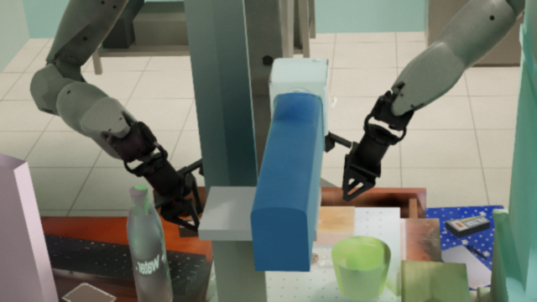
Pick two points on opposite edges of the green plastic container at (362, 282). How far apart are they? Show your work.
Actual size: about 9.5 cm
Edges: (333, 268), (388, 268)
Size in the image = 388 - 333 = 55 px
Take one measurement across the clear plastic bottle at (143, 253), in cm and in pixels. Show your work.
Actual size: about 6.2 cm
Edges: (130, 255), (166, 250)
Size in the image = sqrt((166 - 130)^2 + (255 - 250)^2) = 36 px
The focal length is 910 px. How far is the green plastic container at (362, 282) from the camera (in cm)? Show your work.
Depth = focal length * actual size / size in the image = 910 * 9.5 / 55 = 157.2 cm
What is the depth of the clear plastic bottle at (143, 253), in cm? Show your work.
Depth = focal length * actual size / size in the image = 910 * 6.2 / 36 = 156.7 cm
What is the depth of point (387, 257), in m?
1.584
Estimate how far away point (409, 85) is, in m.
1.790
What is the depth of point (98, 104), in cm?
186.0
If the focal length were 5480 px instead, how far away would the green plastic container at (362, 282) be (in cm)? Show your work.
Depth = focal length * actual size / size in the image = 5480 * 9.5 / 55 = 946.5 cm
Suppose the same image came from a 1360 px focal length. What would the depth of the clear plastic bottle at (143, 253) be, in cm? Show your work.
Depth = focal length * actual size / size in the image = 1360 * 6.2 / 36 = 234.2 cm
